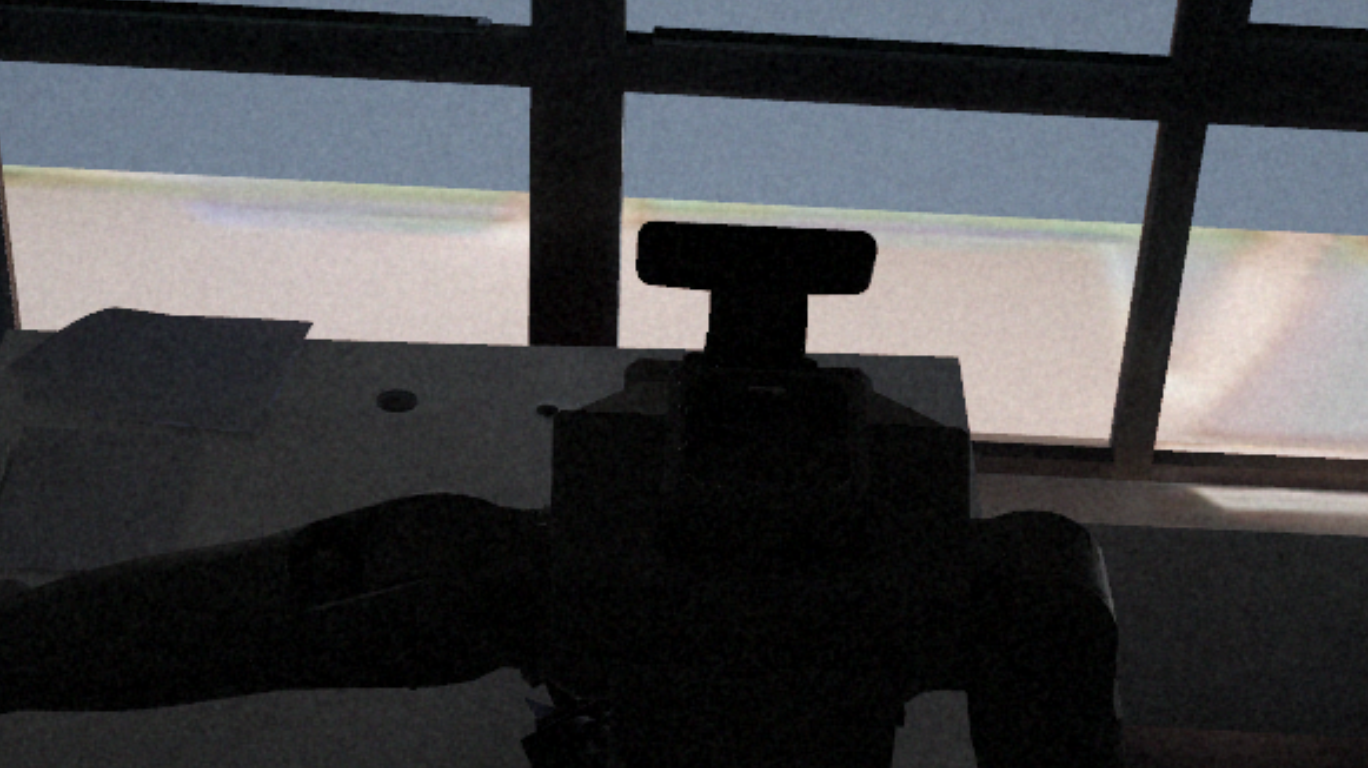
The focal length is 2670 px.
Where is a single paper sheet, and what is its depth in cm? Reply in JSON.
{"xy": [48, 491], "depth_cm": 304.6}
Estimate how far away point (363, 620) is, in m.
1.886
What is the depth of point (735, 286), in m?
1.923
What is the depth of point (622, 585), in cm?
165.4
